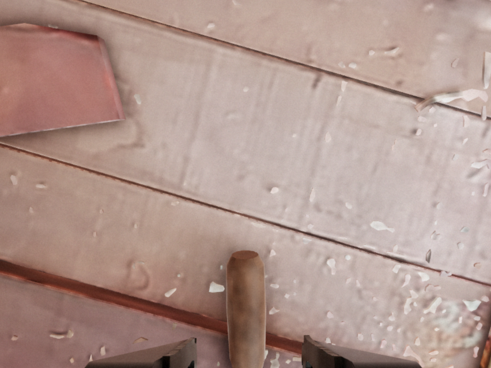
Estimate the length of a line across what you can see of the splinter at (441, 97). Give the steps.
Actual size ≈ 2.6 cm
Endpoints: (415, 108), (461, 90)
Apparent size = √((461 − 415)² + (108 − 90)²) = 49 px
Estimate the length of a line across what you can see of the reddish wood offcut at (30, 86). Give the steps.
Actual size ≈ 5.6 cm
Endpoints: (22, 23), (37, 131)
Apparent size = √((37 − 22)² + (131 − 23)²) = 109 px
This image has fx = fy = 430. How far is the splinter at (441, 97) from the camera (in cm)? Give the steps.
Depth = focal length × actual size / apparent size = 430 × 2.6 / 49 = 22.8 cm
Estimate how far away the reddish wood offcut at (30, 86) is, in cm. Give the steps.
Depth = focal length × actual size / apparent size = 430 × 5.6 / 109 = 22.1 cm
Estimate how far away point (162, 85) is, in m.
0.234
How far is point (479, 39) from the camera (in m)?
0.229
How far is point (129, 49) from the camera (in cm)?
23.2
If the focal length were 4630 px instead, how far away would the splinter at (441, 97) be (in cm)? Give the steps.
Depth = focal length × actual size / apparent size = 4630 × 2.6 / 49 = 245.7 cm
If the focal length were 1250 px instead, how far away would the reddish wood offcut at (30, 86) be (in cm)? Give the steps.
Depth = focal length × actual size / apparent size = 1250 × 5.6 / 109 = 64.2 cm
